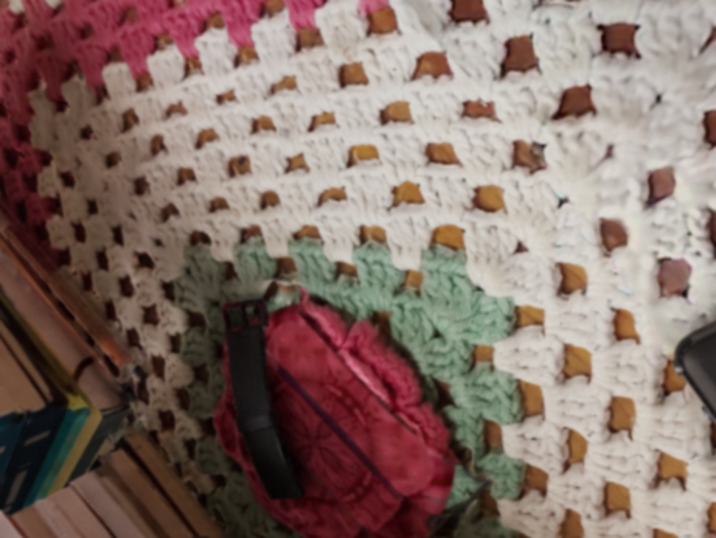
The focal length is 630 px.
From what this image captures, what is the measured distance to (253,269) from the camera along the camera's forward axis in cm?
25.8

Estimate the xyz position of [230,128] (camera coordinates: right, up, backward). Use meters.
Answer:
(-0.053, 0.054, -0.255)

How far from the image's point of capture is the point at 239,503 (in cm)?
28.7

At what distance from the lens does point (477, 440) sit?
0.735 ft

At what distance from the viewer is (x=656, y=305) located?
0.19m

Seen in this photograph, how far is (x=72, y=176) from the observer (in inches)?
12.14

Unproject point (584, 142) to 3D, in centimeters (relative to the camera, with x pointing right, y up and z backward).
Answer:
(6.4, 3.5, -19.7)

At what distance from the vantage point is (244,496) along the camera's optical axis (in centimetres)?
28.4

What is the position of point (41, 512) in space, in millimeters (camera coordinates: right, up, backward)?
(-135, -103, -241)

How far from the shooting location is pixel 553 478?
0.699ft

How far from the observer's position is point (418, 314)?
227mm

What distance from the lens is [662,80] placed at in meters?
0.18

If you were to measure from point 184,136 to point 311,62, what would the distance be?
0.217ft
